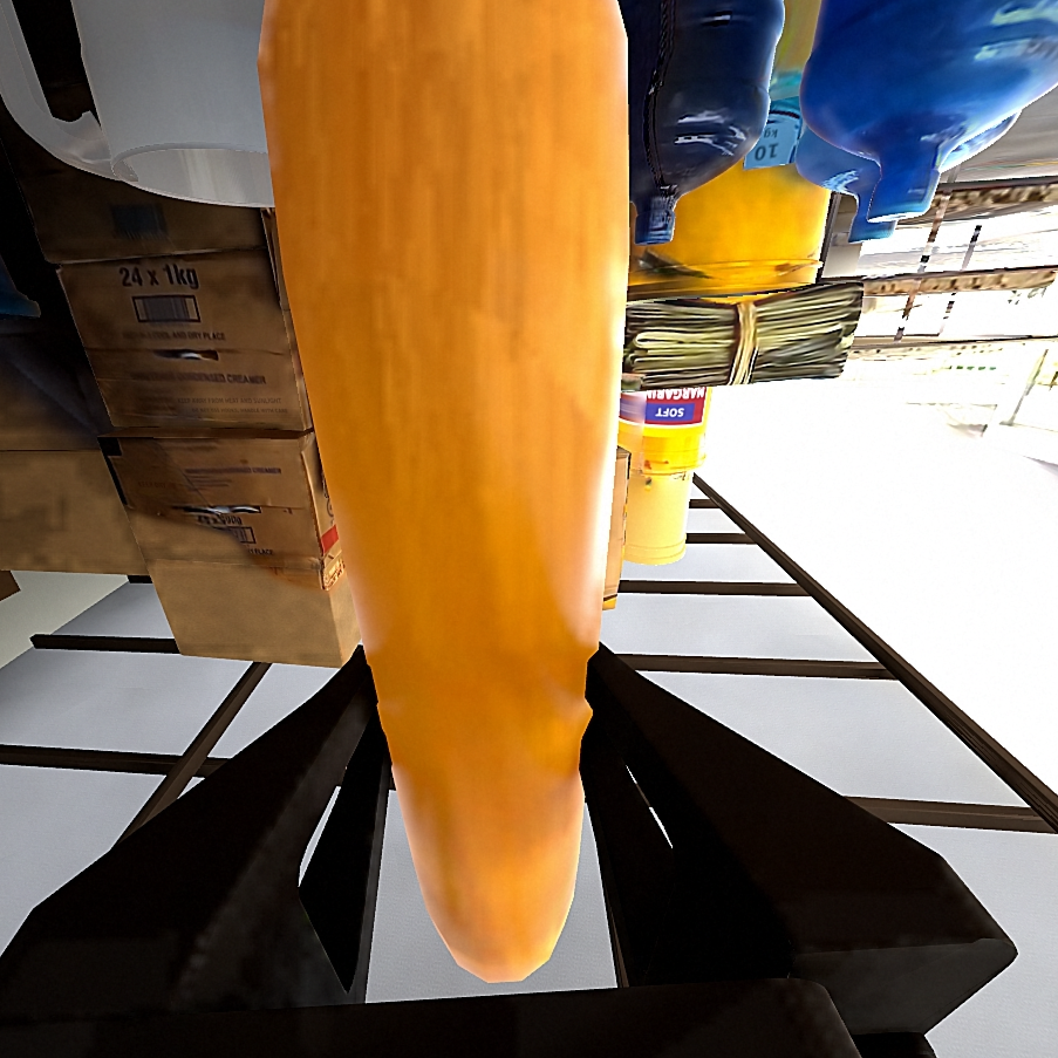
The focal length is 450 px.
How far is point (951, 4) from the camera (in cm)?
41.2
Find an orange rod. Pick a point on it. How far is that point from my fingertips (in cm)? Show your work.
Where the fingertips would meet: pixel (476, 642), depth ≈ 11.6 cm
Orange rod: pixel (465, 368), depth ≈ 5.1 cm
Ahead = object depth - fingertip depth = 5.1 - 11.6 = -6.5 cm
Right of the fingertips ≈ -0.2 cm
Down from the fingertips ≈ -4.9 cm
Distance = √(ahead² + right² + down²) = √((-6.5)² + (-0.2)² + (-4.9)²) = 8.1 cm
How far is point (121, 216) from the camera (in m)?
0.494
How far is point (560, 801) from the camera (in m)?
0.097
